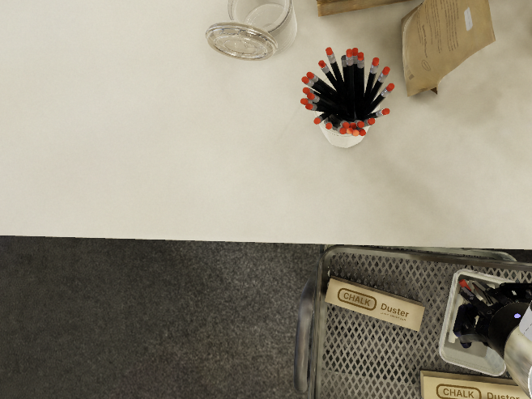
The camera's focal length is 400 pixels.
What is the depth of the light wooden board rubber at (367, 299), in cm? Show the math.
Physical span ≈ 14.8 cm
Edges: (327, 287), (422, 317)
Span in the image = √((422 − 327)² + (317 − 287)²) = 100 px
Depth = focal length × physical span ÷ span in the image = 400 × 14.8 ÷ 100 = 59.2 cm
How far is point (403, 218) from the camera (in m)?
0.572
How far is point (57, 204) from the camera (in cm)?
68.3
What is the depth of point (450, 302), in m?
0.583
